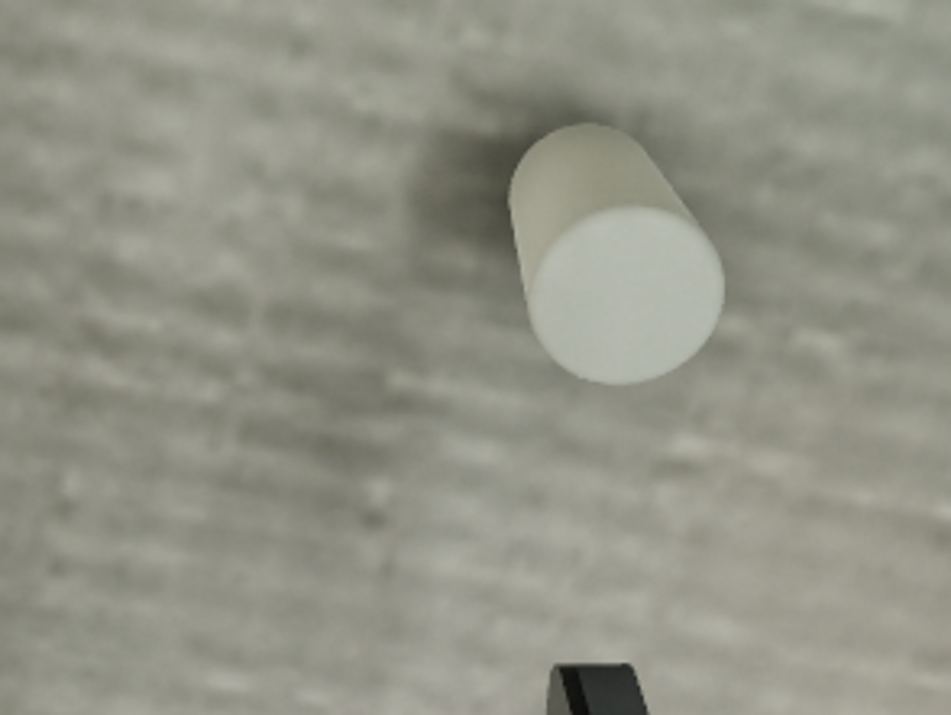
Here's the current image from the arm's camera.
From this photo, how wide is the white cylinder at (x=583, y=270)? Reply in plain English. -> My estimate is 0.018 m.
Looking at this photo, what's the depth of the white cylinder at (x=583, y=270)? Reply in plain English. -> 0.188 m, roughly.
